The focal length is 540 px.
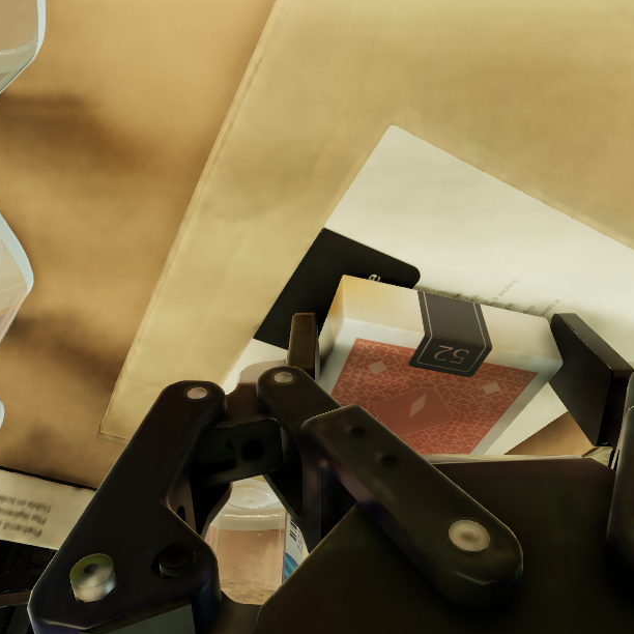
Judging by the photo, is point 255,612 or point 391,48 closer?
point 255,612

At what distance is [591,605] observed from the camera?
6.9cm

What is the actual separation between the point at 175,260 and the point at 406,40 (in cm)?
8.8

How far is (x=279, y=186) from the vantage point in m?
0.142

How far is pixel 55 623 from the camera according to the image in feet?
0.216

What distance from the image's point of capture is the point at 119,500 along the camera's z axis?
84mm

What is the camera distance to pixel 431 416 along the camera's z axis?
0.557 ft

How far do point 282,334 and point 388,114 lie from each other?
8.3cm

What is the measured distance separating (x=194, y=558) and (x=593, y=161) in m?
0.128

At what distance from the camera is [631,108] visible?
125mm

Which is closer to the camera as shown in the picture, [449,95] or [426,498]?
[426,498]

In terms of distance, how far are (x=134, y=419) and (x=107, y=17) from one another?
0.146m

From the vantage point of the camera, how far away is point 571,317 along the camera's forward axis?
0.502 ft

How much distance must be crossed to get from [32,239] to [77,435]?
0.129 m

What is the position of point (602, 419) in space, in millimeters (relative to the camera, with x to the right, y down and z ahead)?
(69, 25, 129)

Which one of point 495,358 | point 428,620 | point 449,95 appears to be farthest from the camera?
point 495,358

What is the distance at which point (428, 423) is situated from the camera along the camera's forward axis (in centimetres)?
17.2

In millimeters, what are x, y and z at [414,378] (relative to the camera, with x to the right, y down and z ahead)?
(29, 18, 157)

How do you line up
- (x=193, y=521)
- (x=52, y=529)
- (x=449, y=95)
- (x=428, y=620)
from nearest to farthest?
1. (x=428, y=620)
2. (x=193, y=521)
3. (x=449, y=95)
4. (x=52, y=529)

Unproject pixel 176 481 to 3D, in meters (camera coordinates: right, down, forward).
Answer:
(-0.024, 0.028, 0.092)

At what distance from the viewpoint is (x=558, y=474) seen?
9.2 cm

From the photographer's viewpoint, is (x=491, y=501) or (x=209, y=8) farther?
(x=209, y=8)

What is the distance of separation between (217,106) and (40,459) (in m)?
0.235
